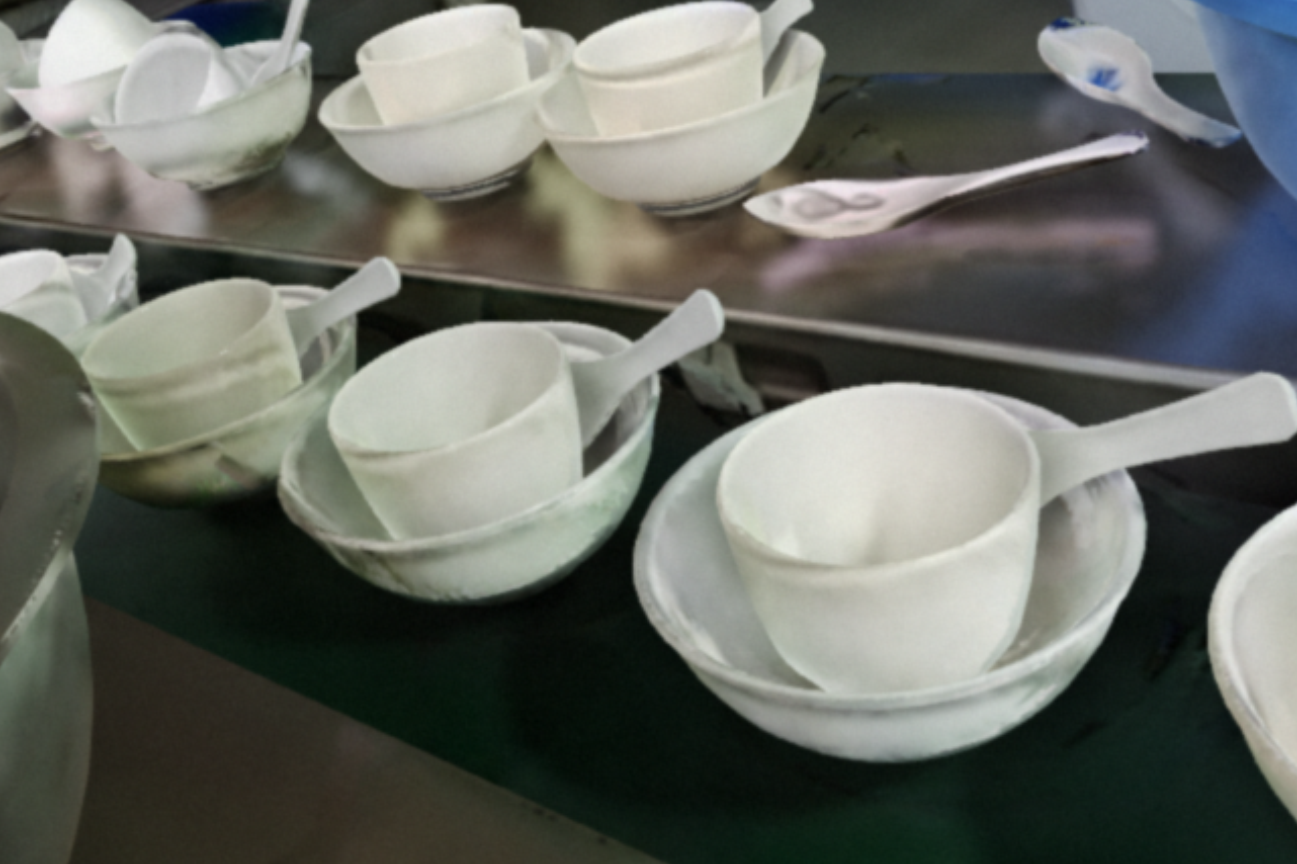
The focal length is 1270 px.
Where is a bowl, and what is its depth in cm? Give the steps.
Position in the image: (725, 158)
Endpoints: (558, 157), (811, 107)
Size in the image = sqrt((811 - 558)**2 + (157 - 107)**2) = 258 px
Real size ~ 9.4 cm
Distance from the camera = focal length * real size / size in the image = 1270 * 9.4 / 258 = 46.3 cm
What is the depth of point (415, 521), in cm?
35.1
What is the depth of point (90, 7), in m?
0.72
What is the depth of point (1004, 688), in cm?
24.9
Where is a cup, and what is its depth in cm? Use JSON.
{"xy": [810, 502], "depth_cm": 32.1}
